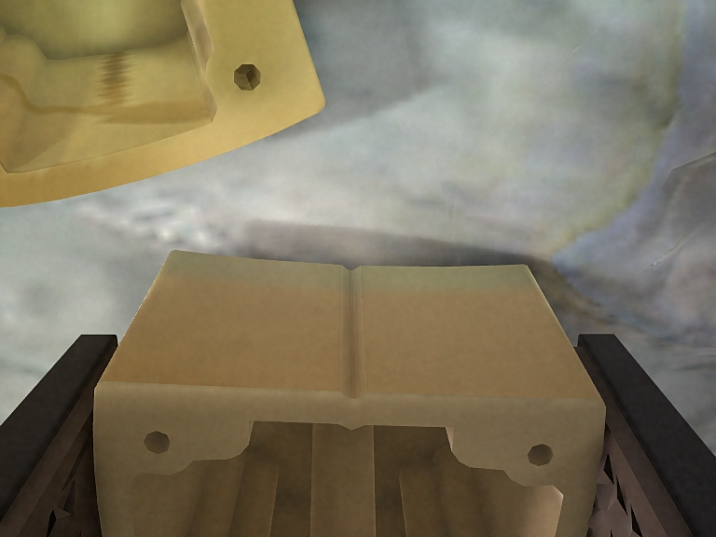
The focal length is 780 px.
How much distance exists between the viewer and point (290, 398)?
69 mm

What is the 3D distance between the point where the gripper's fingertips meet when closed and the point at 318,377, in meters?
0.023

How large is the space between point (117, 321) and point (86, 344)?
3.9 cm

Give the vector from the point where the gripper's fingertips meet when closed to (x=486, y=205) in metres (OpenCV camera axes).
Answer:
(0.018, -0.028, 0.011)

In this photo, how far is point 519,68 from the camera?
97mm

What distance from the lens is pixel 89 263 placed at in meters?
0.119

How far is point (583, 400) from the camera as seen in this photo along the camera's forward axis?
0.070m

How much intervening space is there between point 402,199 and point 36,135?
0.050 m

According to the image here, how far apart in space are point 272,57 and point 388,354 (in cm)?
3.0

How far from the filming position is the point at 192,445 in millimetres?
71

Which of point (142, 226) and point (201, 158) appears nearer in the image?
point (201, 158)

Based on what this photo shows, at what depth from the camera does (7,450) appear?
2.63 inches

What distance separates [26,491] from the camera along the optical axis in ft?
0.206

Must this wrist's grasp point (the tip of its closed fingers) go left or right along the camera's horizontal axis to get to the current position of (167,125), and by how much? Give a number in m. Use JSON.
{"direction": "left", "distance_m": 0.017}

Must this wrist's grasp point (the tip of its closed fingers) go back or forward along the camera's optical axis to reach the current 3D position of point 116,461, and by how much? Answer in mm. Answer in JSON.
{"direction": "back", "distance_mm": 20}

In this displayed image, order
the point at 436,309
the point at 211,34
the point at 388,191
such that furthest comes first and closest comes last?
1. the point at 388,191
2. the point at 436,309
3. the point at 211,34

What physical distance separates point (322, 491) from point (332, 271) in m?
0.026

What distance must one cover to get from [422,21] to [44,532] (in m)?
0.070

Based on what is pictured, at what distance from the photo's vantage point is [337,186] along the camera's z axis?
109 mm

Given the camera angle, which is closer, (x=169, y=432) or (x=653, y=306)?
(x=169, y=432)

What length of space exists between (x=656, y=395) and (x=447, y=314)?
2.3 cm

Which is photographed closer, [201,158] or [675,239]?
[201,158]

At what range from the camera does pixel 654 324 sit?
108mm

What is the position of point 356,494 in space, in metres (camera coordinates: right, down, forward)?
(0.000, 0.025, 0.086)

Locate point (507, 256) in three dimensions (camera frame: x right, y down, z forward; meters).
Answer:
(0.020, -0.002, 0.105)

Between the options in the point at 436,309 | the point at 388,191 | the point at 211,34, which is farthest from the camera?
the point at 388,191

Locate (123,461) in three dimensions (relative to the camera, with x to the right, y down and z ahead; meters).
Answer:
(-0.022, 0.018, 0.072)
